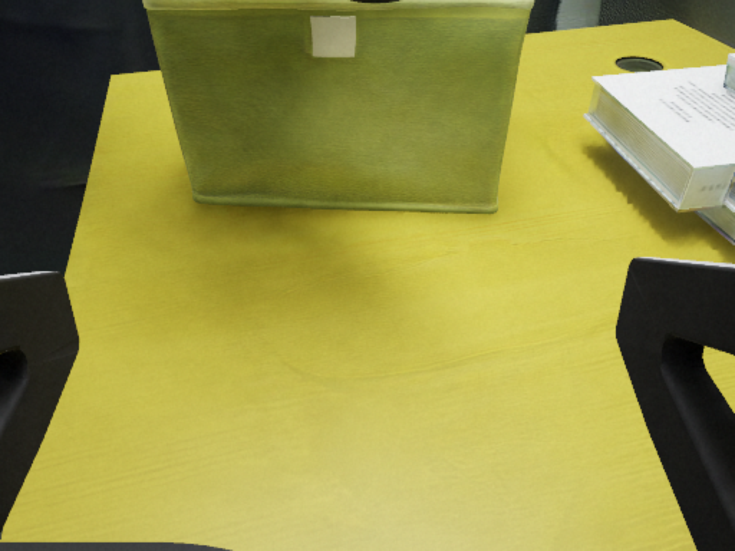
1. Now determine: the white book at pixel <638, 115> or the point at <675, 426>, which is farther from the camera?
The white book at pixel <638, 115>
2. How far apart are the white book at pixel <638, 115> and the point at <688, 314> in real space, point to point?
45.7 cm
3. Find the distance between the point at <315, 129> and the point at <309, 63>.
4.8 cm
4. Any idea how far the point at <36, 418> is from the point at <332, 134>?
39.3 cm
